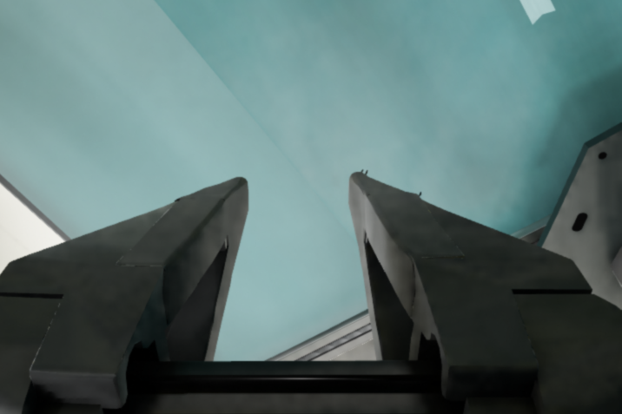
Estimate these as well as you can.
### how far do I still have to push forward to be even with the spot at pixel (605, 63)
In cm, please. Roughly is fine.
14 centimeters

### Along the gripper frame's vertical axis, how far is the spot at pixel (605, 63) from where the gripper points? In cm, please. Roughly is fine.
down 2 centimeters

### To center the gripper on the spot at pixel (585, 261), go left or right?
right

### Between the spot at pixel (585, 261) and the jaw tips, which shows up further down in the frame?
the spot at pixel (585, 261)

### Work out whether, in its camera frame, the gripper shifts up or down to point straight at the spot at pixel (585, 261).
down

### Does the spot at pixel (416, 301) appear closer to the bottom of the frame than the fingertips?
yes

